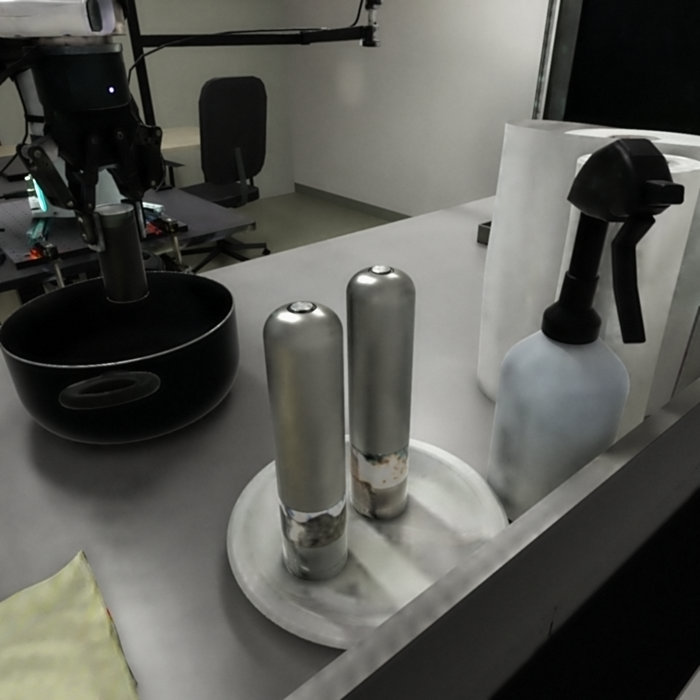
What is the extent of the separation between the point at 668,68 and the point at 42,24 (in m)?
1.186

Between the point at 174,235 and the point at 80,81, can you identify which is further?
the point at 174,235

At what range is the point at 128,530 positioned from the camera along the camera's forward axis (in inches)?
19.09

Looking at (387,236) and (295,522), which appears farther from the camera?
(387,236)

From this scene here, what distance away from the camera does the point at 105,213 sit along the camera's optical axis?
1.725 ft

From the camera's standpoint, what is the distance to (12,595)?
1.361ft

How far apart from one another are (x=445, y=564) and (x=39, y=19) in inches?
19.44

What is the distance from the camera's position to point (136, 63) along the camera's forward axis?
1.263 metres

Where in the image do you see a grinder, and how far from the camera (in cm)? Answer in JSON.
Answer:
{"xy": [371, 472], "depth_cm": 46.3}

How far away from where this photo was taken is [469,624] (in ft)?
1.062

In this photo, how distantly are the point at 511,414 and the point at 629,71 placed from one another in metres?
1.093

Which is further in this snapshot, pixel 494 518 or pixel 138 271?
pixel 138 271

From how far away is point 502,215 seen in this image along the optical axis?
58.1cm

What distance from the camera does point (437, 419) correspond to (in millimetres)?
620

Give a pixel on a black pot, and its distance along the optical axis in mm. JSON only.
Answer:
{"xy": [97, 359], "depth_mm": 733}

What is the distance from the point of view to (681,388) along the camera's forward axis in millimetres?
535

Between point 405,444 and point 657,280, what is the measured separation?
236 mm

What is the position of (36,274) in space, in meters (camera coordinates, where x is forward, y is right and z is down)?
(0.918, -0.507, -0.122)

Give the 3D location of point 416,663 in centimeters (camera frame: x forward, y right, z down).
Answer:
(29.7, 3.5, 16.4)
